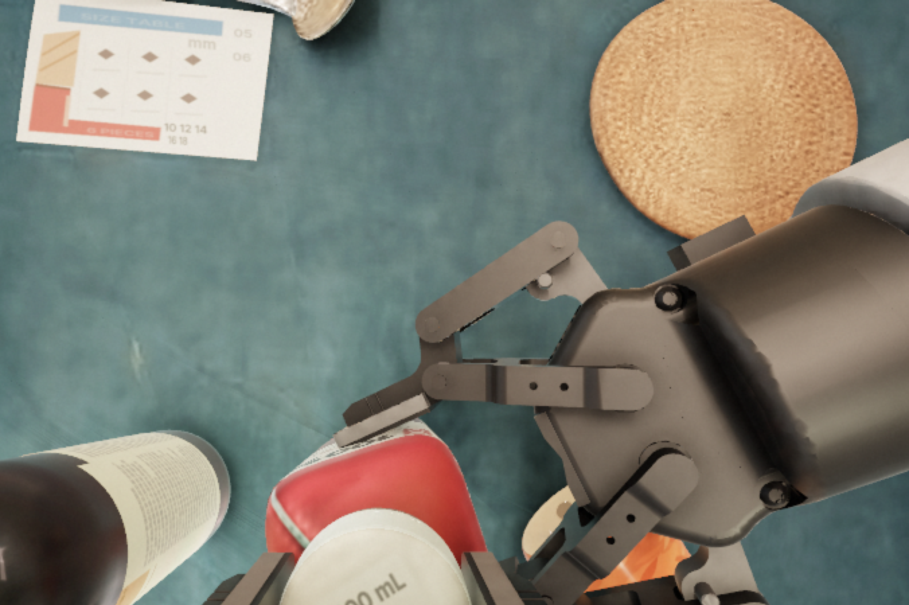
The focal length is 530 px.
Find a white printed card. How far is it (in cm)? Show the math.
Pixel: (136, 97)
Opposite edges: (25, 65), (265, 85)
Size in pixels = sqrt((265 - 25)^2 + (85 - 65)^2) = 241 px
Real size ≈ 14.4 cm
Distance from the camera = focal length * real size / size in pixels = 530 * 14.4 / 241 = 31.7 cm
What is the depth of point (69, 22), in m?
0.321
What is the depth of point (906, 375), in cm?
12.2
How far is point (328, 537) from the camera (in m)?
0.111
